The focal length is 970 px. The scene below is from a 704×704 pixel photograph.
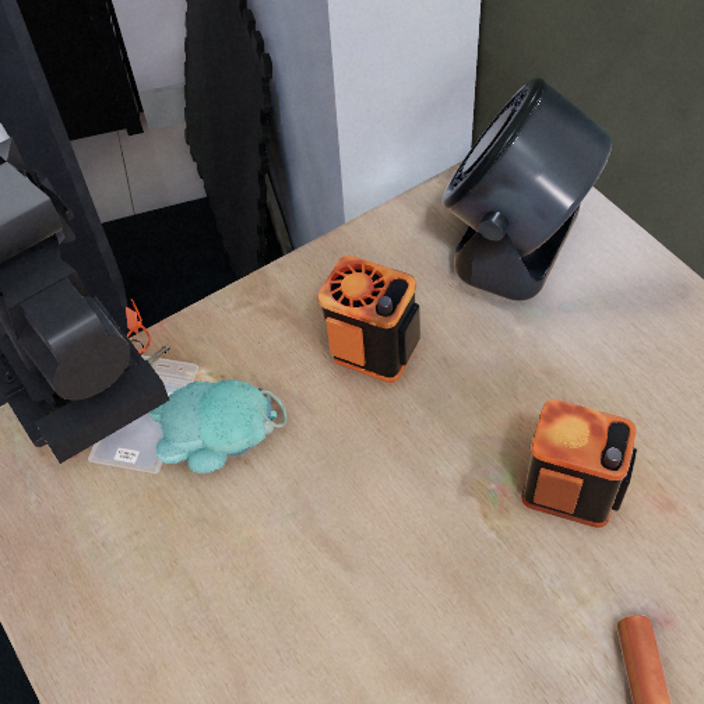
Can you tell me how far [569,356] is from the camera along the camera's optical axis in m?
0.900

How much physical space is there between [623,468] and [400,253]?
0.356 m

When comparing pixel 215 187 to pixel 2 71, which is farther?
pixel 215 187

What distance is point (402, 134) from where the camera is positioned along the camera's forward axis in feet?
3.349

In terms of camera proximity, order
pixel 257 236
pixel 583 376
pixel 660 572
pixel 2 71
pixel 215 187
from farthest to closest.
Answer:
pixel 215 187, pixel 257 236, pixel 2 71, pixel 583 376, pixel 660 572

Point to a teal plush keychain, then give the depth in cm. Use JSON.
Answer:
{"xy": [222, 418], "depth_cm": 83.3}

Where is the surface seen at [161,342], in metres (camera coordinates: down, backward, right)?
(-0.009, -0.934, -0.183)

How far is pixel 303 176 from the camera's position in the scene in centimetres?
138.8

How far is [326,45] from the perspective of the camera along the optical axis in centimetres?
93.2

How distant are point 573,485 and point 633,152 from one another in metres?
0.606

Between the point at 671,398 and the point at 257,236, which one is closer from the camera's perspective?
the point at 671,398

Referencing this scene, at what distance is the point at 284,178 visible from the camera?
1678 millimetres

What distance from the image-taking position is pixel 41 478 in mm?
855

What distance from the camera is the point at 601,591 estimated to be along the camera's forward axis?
2.518 feet

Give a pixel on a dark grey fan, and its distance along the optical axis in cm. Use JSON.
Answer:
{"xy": [516, 213], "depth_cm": 84.7}

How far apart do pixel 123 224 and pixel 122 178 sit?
14.5cm

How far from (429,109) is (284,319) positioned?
0.890 ft

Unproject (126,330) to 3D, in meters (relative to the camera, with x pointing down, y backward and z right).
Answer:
(-0.042, -1.884, -0.436)

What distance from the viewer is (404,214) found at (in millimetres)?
1016
